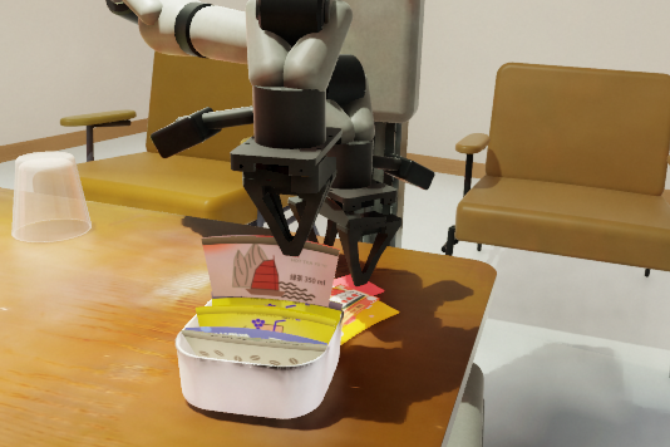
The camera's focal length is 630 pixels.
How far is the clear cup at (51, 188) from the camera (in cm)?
86.1
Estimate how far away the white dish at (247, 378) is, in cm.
51.5
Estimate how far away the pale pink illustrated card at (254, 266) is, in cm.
55.2
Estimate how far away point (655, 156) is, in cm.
203.6
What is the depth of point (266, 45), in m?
0.48
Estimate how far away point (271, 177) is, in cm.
49.4
